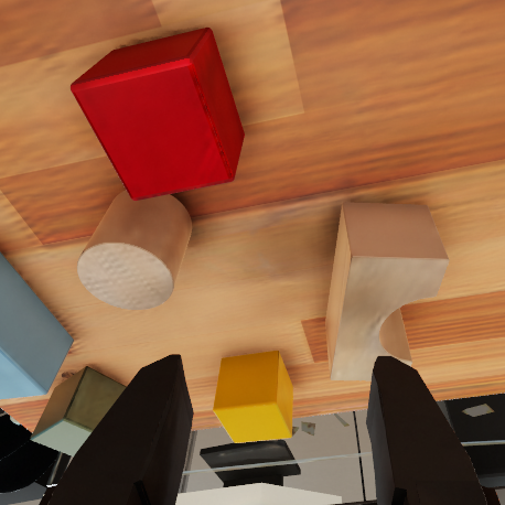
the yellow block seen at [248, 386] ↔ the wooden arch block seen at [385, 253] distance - 3.8 inches
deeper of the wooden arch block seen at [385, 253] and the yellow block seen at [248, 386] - the yellow block
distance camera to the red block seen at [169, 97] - 3.8 inches
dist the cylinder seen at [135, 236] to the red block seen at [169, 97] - 1.8 inches
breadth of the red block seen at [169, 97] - 1.5 inches
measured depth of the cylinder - 4.9 inches
